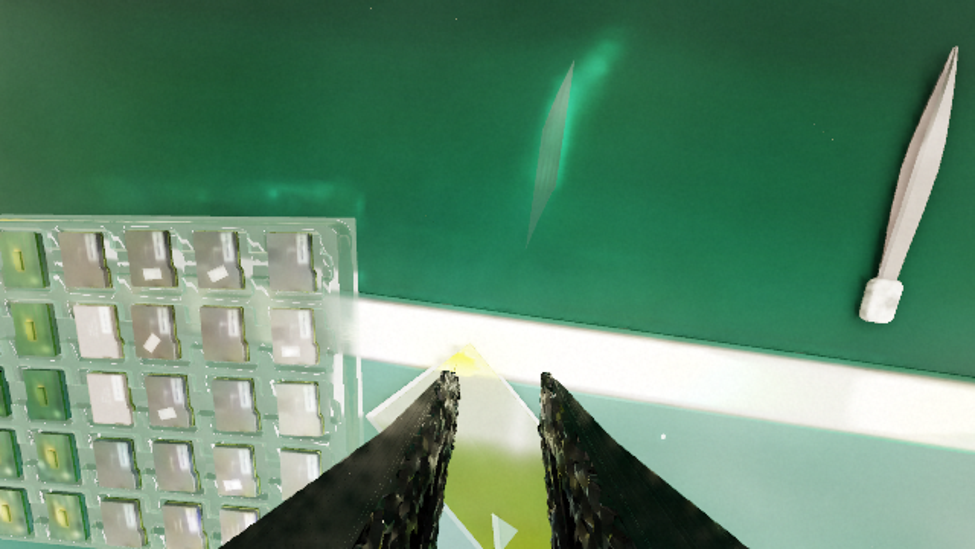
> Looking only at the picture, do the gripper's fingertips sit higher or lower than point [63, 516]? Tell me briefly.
In the picture, the gripper's fingertips appear higher than point [63, 516].
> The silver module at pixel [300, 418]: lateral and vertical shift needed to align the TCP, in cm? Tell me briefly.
The move is 10.7cm left and 6.3cm down.
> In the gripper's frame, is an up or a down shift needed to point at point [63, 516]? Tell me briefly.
You'd move down.
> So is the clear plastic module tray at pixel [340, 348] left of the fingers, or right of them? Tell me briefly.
Left, that's it.
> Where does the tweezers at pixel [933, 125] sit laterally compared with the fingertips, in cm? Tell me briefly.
Something like 18.8cm right.
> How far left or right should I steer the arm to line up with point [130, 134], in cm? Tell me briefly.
From here, 20.6cm left.
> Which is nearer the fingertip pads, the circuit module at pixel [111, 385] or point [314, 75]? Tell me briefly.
The nearer one: point [314, 75].
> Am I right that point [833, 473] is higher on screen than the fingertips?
No.
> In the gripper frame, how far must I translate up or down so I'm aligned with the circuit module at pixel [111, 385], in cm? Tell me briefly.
The gripper should go 5.0cm down.
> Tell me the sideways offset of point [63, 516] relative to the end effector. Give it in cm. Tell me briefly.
26.5cm left, more or less.
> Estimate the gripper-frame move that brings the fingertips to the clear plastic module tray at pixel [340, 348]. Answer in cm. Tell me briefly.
It's 8.4cm left, 2.4cm down and 4.9cm forward in the gripper's frame.
